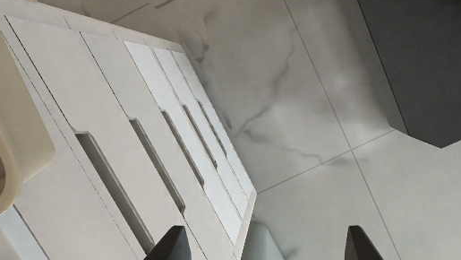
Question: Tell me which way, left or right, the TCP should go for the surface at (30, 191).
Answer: Left

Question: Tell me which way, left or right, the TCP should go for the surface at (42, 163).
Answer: Left

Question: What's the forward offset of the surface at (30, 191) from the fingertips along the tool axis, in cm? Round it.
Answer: ~19 cm

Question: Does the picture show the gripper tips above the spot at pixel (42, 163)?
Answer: No

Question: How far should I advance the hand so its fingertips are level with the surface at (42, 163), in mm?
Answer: ~139 mm

